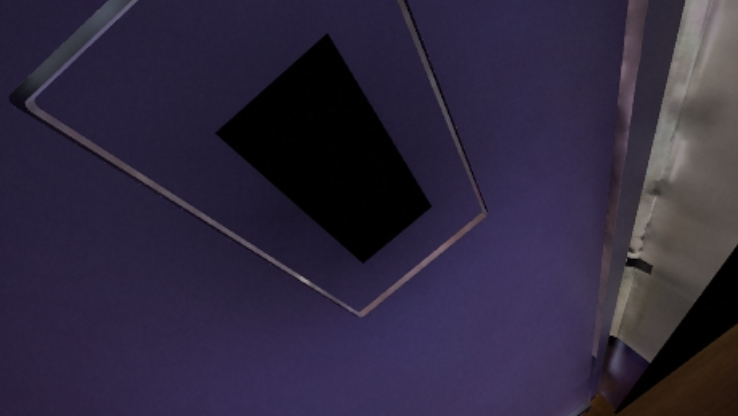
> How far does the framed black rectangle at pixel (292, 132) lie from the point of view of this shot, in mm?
74
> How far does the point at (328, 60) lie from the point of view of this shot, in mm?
69
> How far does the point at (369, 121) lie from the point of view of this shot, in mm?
82
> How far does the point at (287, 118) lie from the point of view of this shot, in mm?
72
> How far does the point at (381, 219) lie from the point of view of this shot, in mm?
103
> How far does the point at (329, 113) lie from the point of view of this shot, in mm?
76
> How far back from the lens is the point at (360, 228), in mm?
101
